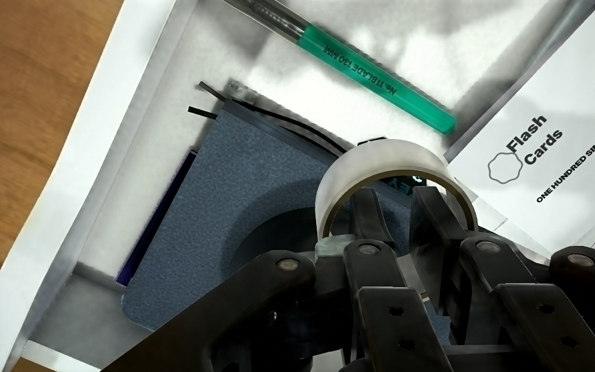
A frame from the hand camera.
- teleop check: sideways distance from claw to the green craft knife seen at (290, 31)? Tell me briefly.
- 29 millimeters left, approximately.
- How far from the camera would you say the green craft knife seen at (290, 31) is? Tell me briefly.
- The green craft knife seen at (290, 31) sits about 259 millimeters away.
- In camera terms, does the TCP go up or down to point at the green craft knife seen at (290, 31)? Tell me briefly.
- It's up.
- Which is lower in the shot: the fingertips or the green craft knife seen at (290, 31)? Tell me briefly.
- In the shot, the fingertips appear lower than the green craft knife seen at (290, 31).
